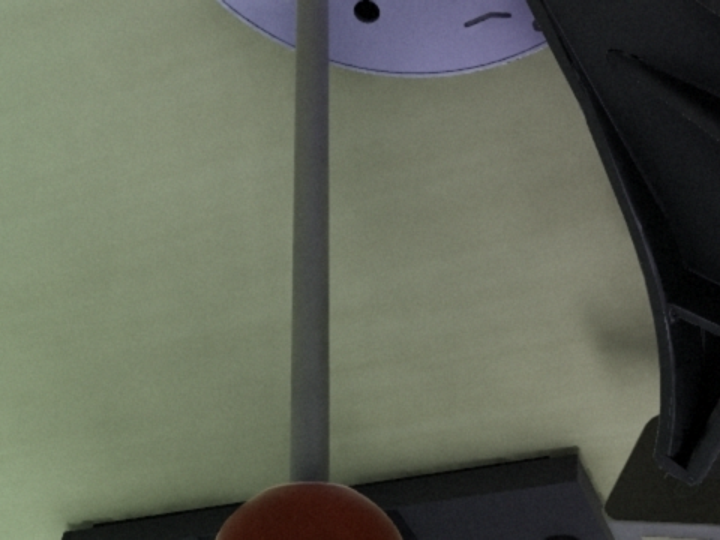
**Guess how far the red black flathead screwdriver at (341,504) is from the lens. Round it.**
About 0.14 metres.

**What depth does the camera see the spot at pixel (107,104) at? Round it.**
About 0.30 metres.

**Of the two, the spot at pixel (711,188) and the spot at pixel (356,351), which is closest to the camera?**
The spot at pixel (711,188).

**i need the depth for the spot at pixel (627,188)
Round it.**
About 0.21 metres.

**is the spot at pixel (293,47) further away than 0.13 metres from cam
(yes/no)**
Yes.

